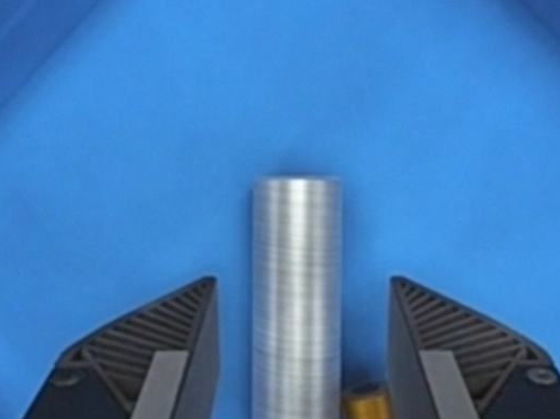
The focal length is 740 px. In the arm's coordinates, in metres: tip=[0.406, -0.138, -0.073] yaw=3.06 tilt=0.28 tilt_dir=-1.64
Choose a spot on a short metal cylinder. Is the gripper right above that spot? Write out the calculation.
Short metal cylinder: pixel (307, 265)
Going straight down, the gripper lands at: (303, 315)
Offset right in the image ≈ 0.002 m
Offset up in the image ≈ 0.012 m
Image right, in the arm's axes = (cos(yaw), sin(yaw)) = (cos(3.06), sin(3.06)) = (-0.997, 0.082)
Image up, in the arm's axes = (-sin(yaw), cos(yaw)) = (-0.082, -0.997)
Move = offset right × image right + offset up × image up = 0.002 × (-0.997, 0.082) + 0.012 × (-0.082, -0.997) = (-0.003, -0.012) m
New position = tip + move = (0.406, -0.138) + (-0.003, -0.012) = (0.403, -0.150) m
Length of the move = √((-0.003)² + (-0.012)²) = 0.012 m
Lined up (within 0.02 m)? 0.012 < 0.02, so yes
